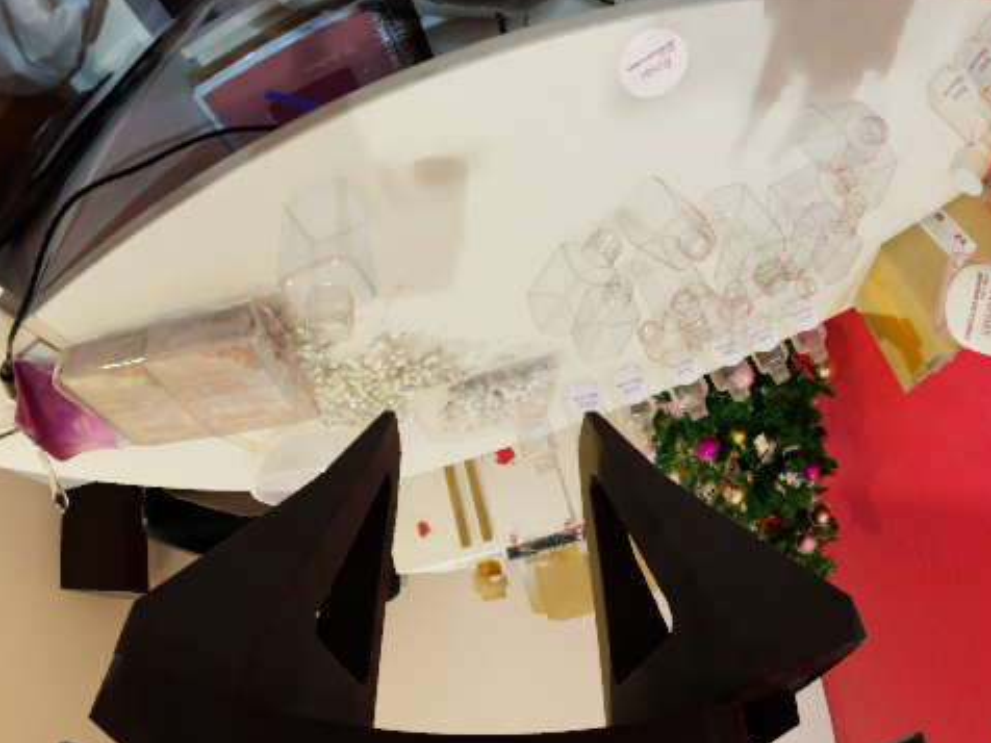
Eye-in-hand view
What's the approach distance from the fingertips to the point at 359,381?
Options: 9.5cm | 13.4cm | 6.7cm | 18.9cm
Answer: 13.4cm
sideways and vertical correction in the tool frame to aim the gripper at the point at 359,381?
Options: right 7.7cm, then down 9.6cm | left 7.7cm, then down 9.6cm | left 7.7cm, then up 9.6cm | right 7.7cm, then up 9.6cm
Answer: left 7.7cm, then down 9.6cm
